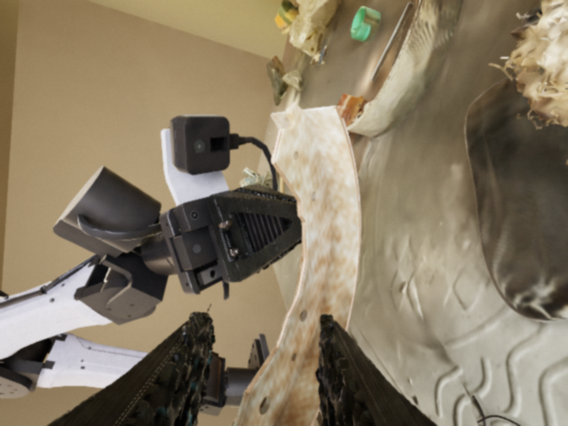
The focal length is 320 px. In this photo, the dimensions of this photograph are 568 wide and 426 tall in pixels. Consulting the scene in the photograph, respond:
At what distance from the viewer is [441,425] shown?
0.720 feet

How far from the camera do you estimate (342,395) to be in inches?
2.49

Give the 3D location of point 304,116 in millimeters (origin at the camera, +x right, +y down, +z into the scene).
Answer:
(11, -49, 163)

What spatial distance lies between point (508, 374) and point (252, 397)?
0.148 m

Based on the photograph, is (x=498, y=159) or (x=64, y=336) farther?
(x=64, y=336)

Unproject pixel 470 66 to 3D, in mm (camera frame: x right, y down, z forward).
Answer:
(150, -118, 254)

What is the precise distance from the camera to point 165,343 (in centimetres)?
7.2

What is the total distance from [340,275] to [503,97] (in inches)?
6.13

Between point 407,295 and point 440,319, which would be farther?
point 407,295

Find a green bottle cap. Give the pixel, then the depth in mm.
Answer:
(366,19), 424 mm

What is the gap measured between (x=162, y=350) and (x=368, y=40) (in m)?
0.487

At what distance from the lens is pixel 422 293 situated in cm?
26.0

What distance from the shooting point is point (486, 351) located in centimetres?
19.8

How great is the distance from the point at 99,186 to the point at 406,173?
0.899 feet

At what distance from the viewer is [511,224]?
0.591 feet

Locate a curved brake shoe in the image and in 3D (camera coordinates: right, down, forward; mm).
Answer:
[396, 103], at (110, -107, 310)

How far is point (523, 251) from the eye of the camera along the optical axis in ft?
0.567

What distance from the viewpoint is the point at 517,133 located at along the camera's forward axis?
0.616 ft

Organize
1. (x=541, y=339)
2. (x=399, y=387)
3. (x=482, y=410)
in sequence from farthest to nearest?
(x=399, y=387) → (x=482, y=410) → (x=541, y=339)
